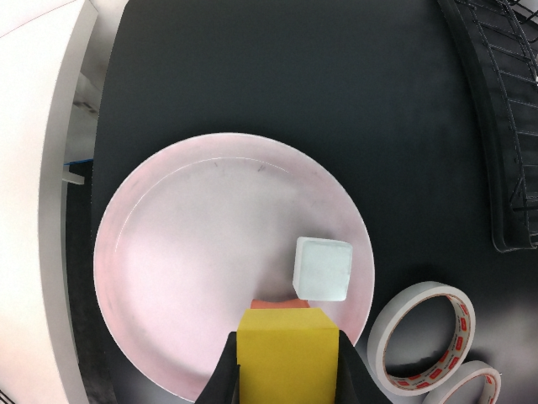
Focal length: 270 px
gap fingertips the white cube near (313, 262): 5cm
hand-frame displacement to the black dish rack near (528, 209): right by 19cm / up by 3cm / forward by 6cm
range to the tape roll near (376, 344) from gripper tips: 10cm
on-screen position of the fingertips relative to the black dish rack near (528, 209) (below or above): below
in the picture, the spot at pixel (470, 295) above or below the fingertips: above
